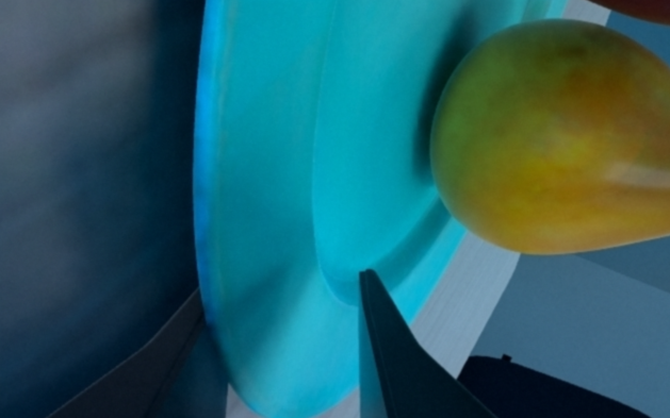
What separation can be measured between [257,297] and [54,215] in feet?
0.122

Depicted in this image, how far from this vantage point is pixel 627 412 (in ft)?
5.073

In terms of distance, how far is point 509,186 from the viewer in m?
0.165

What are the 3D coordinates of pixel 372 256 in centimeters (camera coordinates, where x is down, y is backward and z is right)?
(1.4, -19.5, 1.1)

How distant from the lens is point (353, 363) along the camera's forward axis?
0.186 m

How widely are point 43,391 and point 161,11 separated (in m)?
0.055

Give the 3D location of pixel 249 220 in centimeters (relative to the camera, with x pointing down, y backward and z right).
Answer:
(0.2, -9.5, -1.2)

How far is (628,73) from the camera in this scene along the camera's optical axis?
6.20 inches

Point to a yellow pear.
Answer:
(505,148)

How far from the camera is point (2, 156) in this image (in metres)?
0.070

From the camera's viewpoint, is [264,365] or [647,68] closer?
[264,365]

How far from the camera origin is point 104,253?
0.092 metres

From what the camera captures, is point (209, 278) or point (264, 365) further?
point (264, 365)

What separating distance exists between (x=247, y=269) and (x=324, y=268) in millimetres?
59

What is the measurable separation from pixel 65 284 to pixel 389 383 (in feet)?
0.145

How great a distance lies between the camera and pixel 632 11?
0.448ft

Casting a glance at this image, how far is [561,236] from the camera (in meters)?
0.174

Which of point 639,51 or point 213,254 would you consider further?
point 639,51
